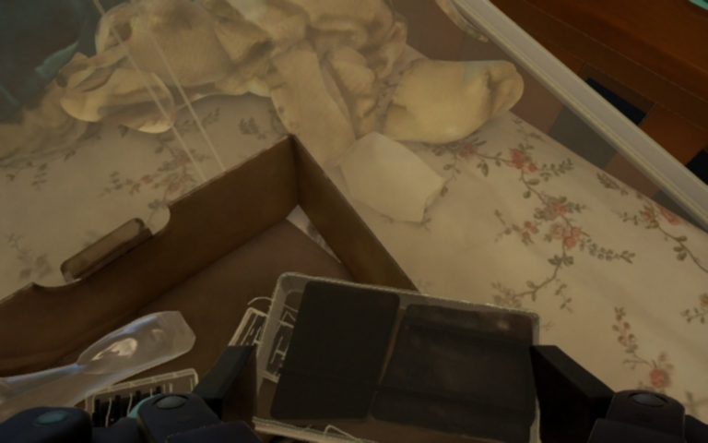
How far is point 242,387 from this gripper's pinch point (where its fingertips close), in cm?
4.5

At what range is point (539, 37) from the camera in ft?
1.49

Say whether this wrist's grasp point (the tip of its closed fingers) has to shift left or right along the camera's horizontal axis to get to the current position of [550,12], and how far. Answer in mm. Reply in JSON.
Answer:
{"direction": "right", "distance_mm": 144}

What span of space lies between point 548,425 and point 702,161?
1243 millimetres

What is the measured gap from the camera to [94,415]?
0.36 meters

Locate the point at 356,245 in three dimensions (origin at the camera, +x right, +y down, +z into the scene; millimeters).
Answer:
(2, 16, 361)

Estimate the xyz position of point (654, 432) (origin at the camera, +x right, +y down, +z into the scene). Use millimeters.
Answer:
(43, 30, 74)

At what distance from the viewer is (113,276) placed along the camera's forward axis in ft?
1.17

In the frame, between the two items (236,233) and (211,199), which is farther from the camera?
(236,233)

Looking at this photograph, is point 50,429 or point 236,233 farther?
point 236,233

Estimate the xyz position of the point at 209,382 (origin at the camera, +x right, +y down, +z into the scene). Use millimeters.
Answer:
(-31, 34, 111)

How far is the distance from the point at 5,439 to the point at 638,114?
4.385 ft

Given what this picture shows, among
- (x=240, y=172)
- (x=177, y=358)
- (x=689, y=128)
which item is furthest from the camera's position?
(x=689, y=128)

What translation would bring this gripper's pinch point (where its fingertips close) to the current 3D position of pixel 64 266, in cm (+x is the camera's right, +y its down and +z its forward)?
(-18.6, -1.6, 16.9)

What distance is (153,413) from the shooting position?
9.0cm

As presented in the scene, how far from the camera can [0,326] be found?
0.32 meters

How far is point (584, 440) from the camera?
10.5 centimetres

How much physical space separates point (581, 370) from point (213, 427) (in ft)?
0.27

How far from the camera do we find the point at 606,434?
73mm

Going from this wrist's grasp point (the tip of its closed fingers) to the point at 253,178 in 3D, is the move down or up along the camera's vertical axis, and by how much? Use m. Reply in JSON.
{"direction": "up", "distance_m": 0.073}

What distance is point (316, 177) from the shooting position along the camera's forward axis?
14.13 inches

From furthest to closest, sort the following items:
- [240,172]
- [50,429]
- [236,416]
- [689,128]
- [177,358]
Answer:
[689,128]
[177,358]
[240,172]
[236,416]
[50,429]

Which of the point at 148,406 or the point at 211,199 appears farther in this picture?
the point at 211,199

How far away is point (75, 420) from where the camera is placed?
88 millimetres

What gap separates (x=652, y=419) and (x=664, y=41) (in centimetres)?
36.9

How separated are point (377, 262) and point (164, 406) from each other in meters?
0.25

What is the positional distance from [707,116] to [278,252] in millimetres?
350
